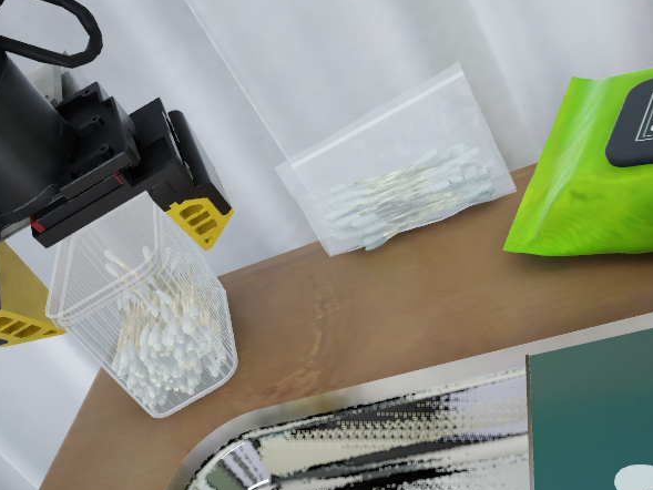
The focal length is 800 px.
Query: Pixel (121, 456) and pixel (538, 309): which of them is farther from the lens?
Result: pixel (121, 456)
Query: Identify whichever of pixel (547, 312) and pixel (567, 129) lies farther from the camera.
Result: pixel (567, 129)
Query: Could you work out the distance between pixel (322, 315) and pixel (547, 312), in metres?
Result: 0.123
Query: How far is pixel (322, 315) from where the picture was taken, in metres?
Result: 0.415
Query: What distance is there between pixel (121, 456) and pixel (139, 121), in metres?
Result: 0.168
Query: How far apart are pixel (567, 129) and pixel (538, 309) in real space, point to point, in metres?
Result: 0.103
